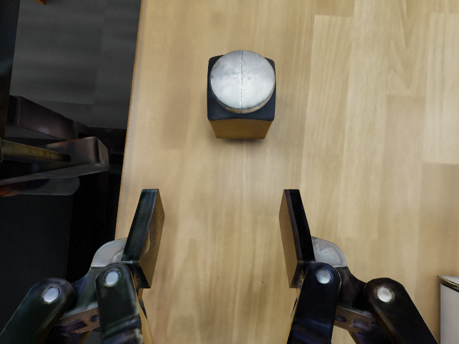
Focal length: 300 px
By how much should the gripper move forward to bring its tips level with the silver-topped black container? 1.1 in along the approach axis.
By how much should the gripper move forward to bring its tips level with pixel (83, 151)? 1.8 in along the approach axis.
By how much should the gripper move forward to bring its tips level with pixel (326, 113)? 3.2 in along the approach axis.
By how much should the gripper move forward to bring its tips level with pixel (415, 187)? 1.7 in along the approach axis.
